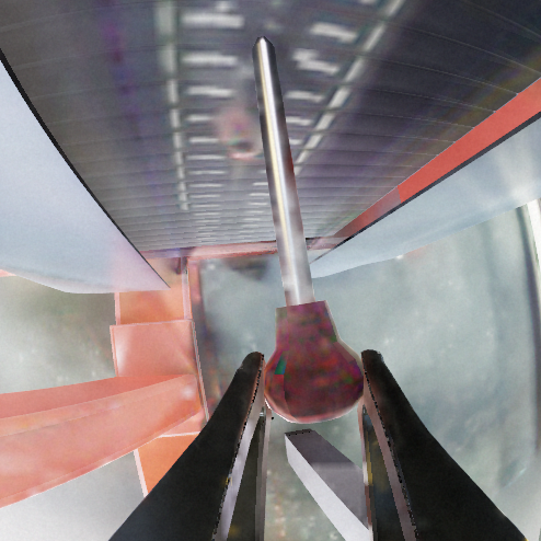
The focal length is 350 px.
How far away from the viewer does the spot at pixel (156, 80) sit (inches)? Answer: Maybe 4.9 in.
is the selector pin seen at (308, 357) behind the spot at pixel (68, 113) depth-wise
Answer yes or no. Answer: no
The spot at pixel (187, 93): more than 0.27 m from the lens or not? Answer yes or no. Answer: no
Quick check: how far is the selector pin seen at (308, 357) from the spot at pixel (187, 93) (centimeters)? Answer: About 12.2 cm.
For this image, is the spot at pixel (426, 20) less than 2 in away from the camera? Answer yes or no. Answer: no
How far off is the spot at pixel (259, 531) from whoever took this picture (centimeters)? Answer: 7.2 cm from the camera.
